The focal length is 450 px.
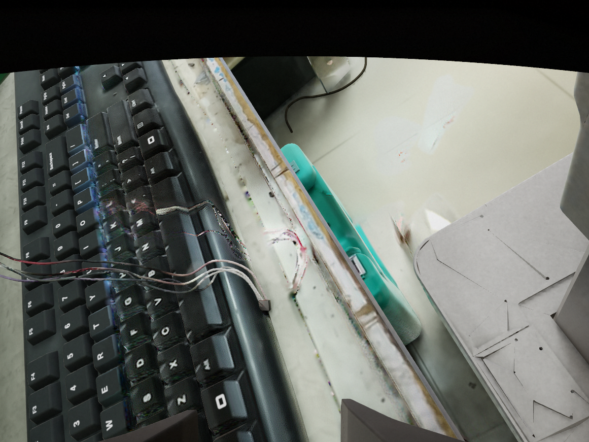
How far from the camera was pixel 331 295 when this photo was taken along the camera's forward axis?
9.55 inches

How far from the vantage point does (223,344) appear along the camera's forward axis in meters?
0.241

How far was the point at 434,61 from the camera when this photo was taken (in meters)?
1.157

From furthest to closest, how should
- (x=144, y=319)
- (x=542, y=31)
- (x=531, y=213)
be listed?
1. (x=531, y=213)
2. (x=144, y=319)
3. (x=542, y=31)

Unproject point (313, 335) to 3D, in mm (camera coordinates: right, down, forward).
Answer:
(10, 60, 237)

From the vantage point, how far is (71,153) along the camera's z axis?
34.8cm

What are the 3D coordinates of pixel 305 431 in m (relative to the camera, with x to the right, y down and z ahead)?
(0.005, 0.101, 0.218)

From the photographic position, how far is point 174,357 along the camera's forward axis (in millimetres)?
243

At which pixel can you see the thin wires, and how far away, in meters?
(221, 270), 0.252 meters

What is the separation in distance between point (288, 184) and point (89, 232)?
0.146m

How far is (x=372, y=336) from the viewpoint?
0.689 ft

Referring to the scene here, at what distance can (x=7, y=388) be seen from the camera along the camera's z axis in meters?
0.303

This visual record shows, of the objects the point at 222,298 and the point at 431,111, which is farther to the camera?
the point at 431,111

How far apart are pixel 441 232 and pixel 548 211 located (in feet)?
0.512

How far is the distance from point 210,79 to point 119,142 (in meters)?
0.083

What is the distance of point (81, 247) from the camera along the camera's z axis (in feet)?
0.982

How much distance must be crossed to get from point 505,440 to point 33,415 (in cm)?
78.6

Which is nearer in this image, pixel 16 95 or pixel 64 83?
pixel 64 83
